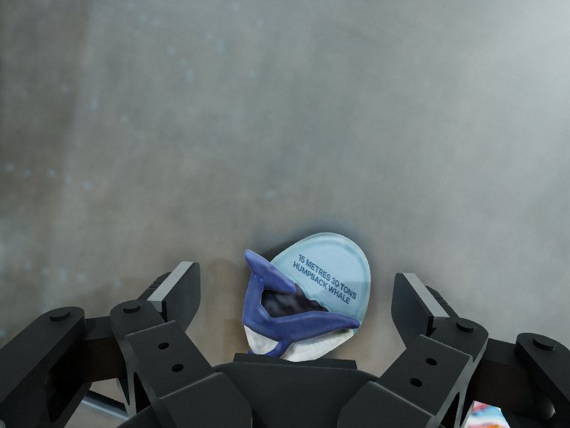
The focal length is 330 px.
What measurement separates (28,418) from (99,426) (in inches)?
6.10

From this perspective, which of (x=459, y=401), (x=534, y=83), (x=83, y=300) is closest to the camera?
(x=459, y=401)

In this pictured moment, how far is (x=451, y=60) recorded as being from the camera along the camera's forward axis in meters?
0.137

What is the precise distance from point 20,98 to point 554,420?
0.230 metres

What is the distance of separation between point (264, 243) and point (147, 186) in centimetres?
6.2

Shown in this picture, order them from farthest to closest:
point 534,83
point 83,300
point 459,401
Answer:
point 83,300 > point 534,83 > point 459,401

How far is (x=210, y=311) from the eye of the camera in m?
0.170

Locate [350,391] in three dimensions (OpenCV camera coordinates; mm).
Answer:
(15, 39, 74)

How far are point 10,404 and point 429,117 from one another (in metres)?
0.162

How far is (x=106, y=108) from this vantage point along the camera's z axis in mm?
150

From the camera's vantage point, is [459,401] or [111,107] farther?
[111,107]

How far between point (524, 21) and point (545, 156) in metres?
0.056

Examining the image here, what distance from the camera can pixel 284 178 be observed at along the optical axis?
15.2 cm

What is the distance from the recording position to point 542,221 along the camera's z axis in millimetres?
151

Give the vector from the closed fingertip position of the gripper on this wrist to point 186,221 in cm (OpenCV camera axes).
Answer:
(-5.2, -2.7, 0.8)

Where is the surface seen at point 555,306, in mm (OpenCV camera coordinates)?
(130, 44, 160)

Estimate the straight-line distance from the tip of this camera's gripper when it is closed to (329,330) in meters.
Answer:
0.028

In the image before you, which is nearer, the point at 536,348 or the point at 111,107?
the point at 536,348

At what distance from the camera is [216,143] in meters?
0.150

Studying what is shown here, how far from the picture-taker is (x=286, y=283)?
151 mm

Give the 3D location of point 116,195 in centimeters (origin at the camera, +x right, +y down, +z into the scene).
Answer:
(-8.0, -0.9, 15.9)

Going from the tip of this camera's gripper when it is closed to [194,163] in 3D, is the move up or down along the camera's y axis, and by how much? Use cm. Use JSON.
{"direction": "up", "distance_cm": 5.4}

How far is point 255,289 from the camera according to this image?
151mm

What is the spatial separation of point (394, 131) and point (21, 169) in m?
0.174

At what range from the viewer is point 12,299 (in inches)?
6.88

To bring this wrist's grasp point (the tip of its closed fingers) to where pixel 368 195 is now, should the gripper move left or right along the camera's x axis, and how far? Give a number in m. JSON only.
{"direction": "right", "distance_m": 0.033}

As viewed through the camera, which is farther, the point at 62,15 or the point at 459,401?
the point at 62,15
